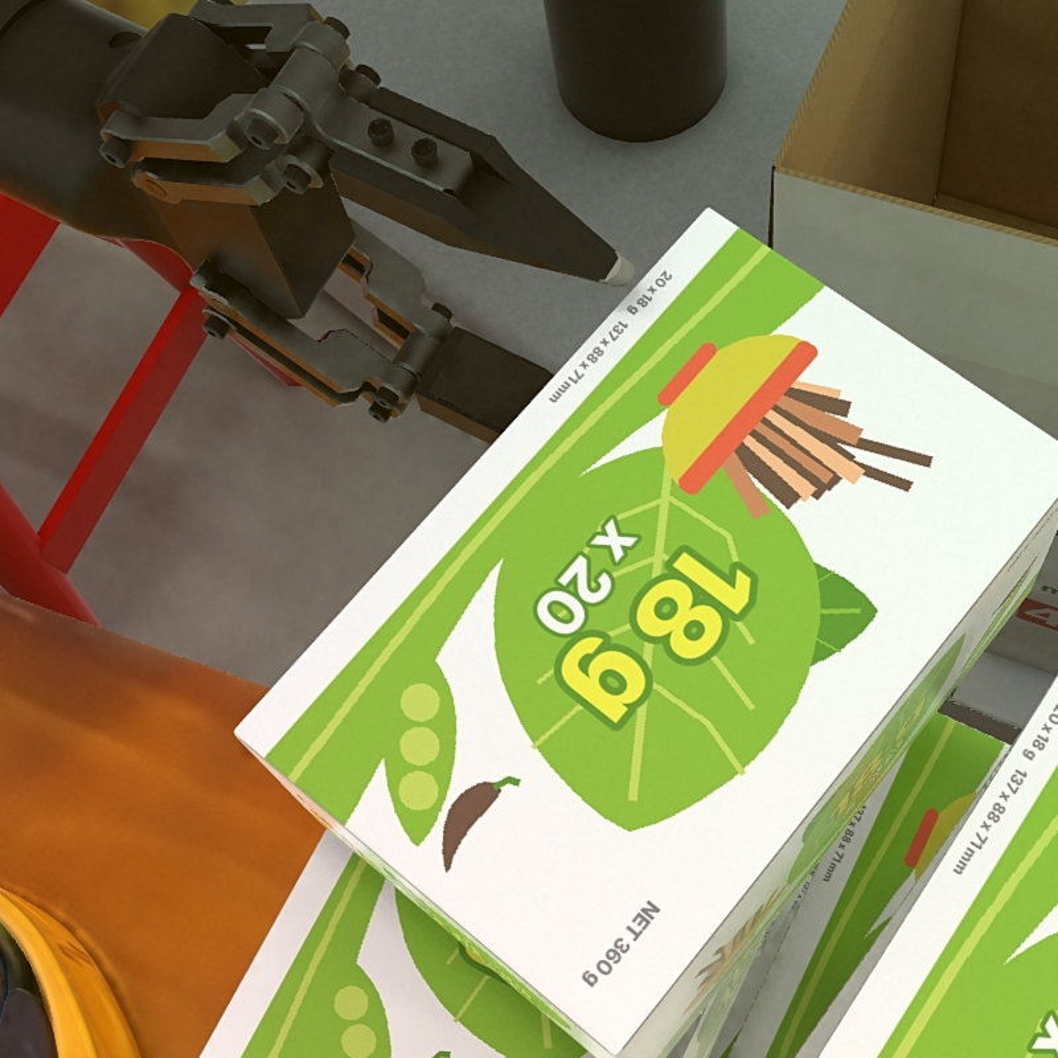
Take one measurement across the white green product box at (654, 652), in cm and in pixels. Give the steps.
Physical size: about 14.0 cm
Edges: (430, 916), (916, 346)
Size in pixels = sqrt((916 - 430)^2 + (916 - 346)^2) = 749 px
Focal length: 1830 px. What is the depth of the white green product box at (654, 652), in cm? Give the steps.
Depth = focal length * physical size / size in pixels = 1830 * 14.0 / 749 = 34.2 cm
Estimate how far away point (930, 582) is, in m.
0.336
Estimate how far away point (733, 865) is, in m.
0.319
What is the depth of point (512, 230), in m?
0.353
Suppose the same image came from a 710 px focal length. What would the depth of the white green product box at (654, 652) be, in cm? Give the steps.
Depth = focal length * physical size / size in pixels = 710 * 14.0 / 749 = 13.3 cm
